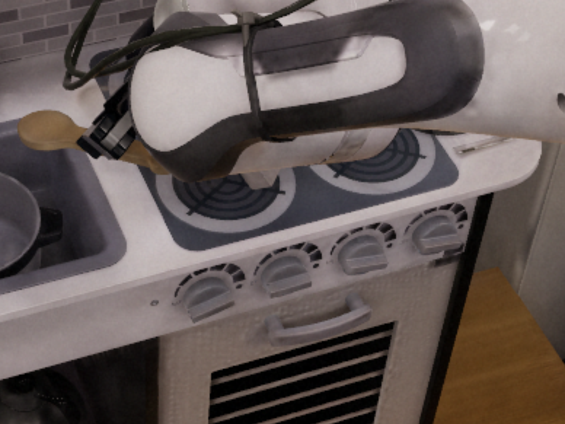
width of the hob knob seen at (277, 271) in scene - 40 mm
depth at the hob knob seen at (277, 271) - 1190 mm
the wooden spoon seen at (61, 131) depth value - 1149 mm
